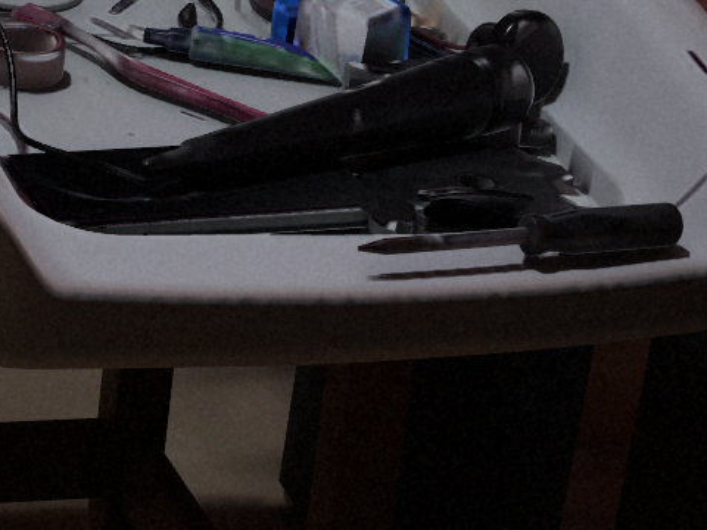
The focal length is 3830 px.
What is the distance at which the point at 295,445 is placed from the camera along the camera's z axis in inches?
99.35

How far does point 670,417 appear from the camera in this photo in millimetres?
2005

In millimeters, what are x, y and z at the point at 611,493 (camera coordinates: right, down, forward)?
(177, 157, 2621)

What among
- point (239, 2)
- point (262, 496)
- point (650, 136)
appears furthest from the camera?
point (262, 496)

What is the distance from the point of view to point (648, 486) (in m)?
2.033

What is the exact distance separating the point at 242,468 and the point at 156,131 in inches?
37.16

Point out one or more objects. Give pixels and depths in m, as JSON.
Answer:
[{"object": "black cord", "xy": [8, 50], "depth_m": 1.615}, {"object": "long black tapered cylinder", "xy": [326, 133], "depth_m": 1.620}, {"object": "pink toothbrush", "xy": [46, 16], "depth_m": 1.725}, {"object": "black handled screwdriver", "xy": [592, 227], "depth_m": 1.560}]

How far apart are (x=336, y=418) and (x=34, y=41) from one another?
22.9cm

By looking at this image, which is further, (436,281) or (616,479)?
(616,479)

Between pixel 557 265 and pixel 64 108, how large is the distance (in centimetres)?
24.6

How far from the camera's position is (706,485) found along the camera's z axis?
1.970m

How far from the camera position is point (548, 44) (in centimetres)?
171.6

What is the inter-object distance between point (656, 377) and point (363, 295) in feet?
1.749

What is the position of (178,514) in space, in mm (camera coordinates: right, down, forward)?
(-92, 132, 2029)

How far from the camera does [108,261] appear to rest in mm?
1501

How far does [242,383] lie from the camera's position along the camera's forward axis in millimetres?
2715

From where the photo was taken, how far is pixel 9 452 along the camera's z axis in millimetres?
2099

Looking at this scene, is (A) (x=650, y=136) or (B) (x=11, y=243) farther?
(A) (x=650, y=136)
